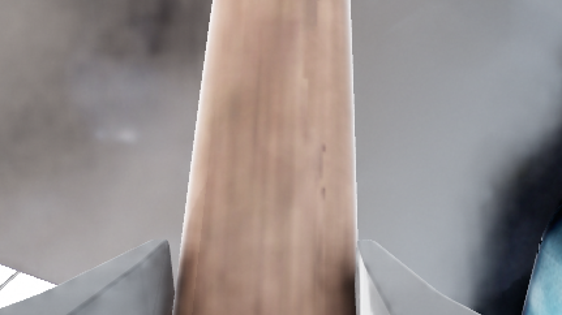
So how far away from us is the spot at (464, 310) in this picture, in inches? about 2.8 inches
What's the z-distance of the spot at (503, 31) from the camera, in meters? about 0.306 meters
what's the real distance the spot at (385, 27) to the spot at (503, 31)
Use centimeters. about 5.7 centimeters
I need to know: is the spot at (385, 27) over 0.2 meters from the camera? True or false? true
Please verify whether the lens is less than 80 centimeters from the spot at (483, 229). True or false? true
